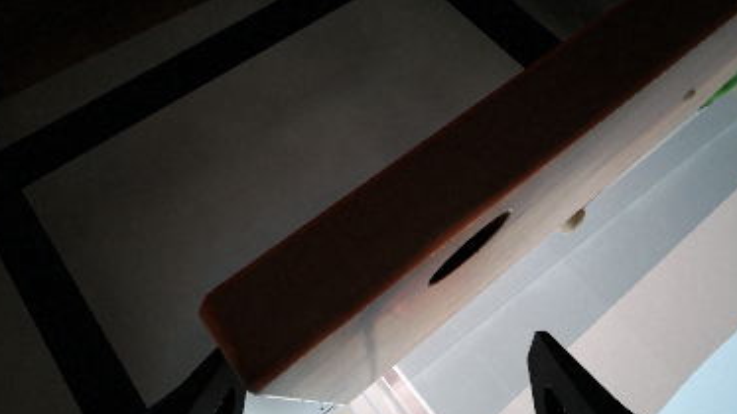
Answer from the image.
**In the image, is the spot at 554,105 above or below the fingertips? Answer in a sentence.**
In the image, the spot at 554,105 is above the fingertips.

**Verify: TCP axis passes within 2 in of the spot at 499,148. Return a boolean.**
false

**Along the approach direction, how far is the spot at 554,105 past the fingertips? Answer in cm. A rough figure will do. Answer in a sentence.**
Along the tool axis, the spot at 554,105 sits beyond the tool tip by 2 cm.

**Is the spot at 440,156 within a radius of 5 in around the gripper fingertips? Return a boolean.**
true

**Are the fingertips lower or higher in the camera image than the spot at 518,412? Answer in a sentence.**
The fingertips are higher in the camera image.

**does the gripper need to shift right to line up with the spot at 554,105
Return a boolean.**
true

